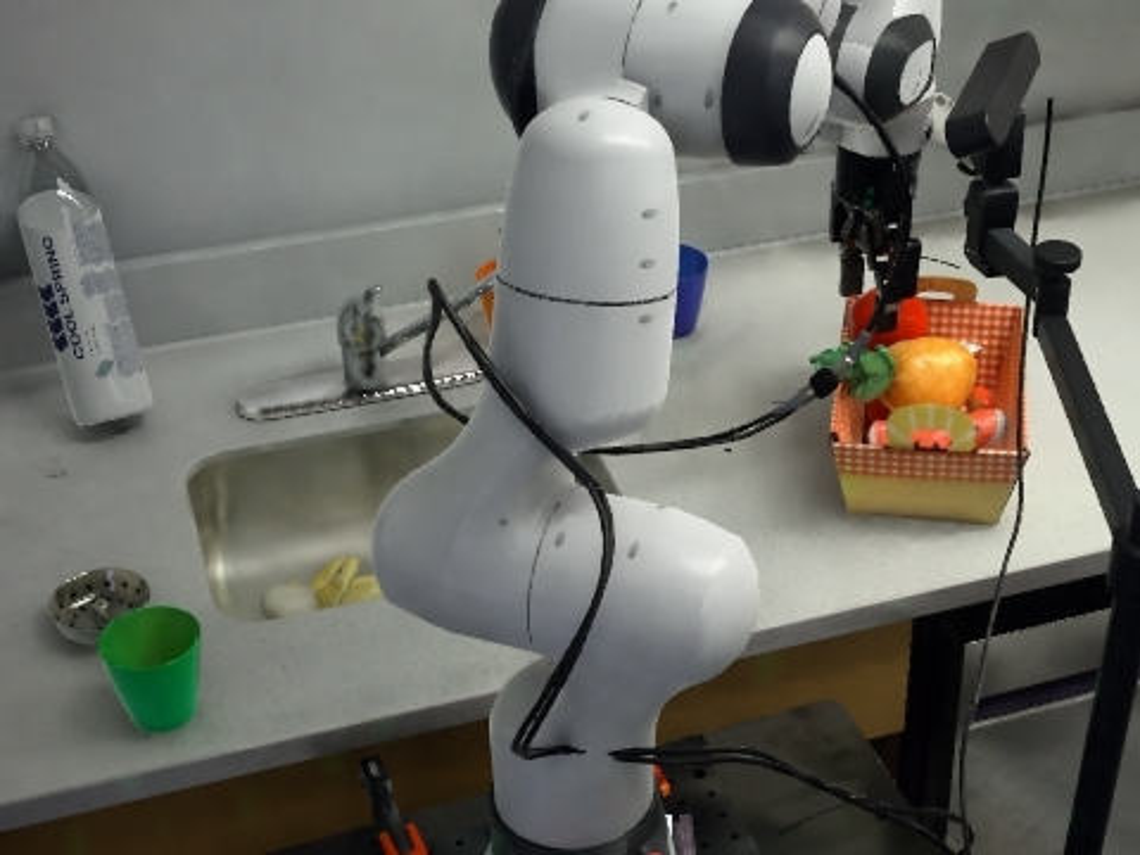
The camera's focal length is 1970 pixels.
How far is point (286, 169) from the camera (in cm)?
201.0
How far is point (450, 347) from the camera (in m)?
2.06
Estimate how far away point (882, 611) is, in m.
1.74
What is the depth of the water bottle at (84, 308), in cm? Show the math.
Real span ≈ 27.7 cm
Endpoints: (37, 138), (116, 420)
Apparent span = √((116 − 37)² + (420 − 138)²) = 293 px
Distance = focal length × real span ÷ apparent span = 1970 × 27.7 ÷ 293 = 186.2 cm
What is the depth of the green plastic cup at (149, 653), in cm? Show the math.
Real span ≈ 9.9 cm
Endpoints: (149, 606), (149, 730)
Apparent span = 730 − 606 = 124 px
Distance = focal length × real span ÷ apparent span = 1970 × 9.9 ÷ 124 = 157.3 cm
